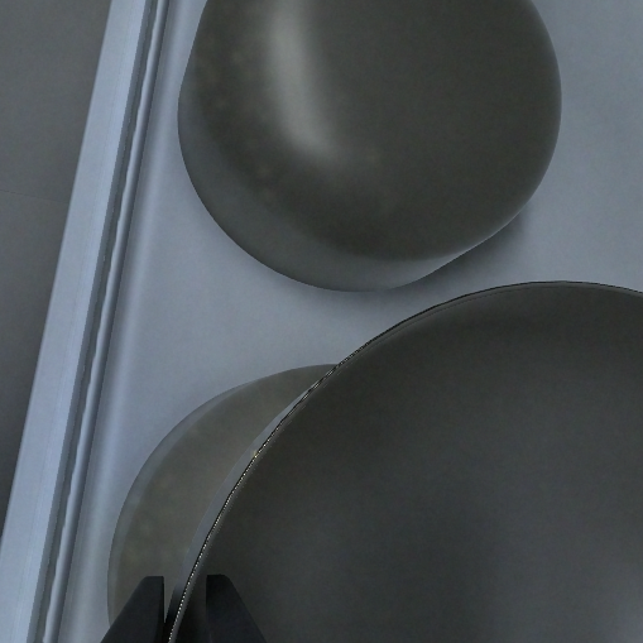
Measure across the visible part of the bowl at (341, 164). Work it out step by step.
True span ≈ 12.2 cm
Edge pixels: (178, 103), (561, 103)
Span in pixels = 561 - 178 = 383 px
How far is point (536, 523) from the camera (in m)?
0.136
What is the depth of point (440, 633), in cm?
13.1
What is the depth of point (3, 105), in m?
1.146
